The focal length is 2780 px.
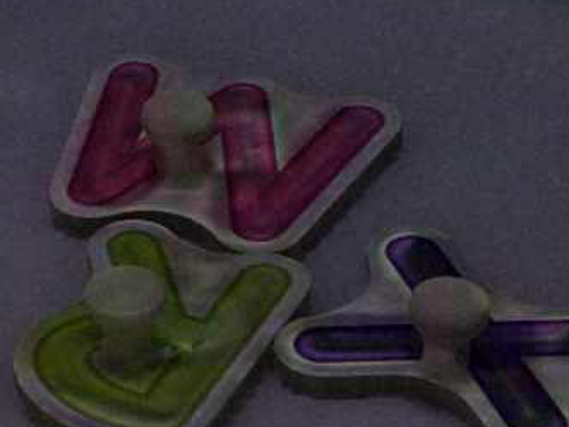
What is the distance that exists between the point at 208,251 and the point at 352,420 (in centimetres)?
3.8

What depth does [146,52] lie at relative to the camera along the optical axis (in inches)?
17.60

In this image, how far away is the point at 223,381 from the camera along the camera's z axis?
14.72 inches

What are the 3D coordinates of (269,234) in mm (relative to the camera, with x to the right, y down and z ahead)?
(-2, 3, 401)

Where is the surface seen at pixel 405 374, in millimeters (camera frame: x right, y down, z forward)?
(16, 22, 376)

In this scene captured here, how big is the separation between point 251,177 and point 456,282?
50 millimetres

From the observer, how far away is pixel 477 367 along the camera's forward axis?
37.7 cm

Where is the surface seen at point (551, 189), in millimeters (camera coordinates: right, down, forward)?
(40, -4, 418)

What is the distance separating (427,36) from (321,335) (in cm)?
8.5

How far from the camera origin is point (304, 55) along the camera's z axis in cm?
44.7

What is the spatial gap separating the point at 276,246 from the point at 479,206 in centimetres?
3.4

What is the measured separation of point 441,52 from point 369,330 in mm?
79

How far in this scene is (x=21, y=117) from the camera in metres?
0.431

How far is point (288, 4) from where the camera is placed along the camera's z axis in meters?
0.460

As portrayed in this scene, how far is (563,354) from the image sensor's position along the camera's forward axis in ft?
1.247

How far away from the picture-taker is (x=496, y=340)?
382mm

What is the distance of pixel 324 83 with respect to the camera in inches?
17.35
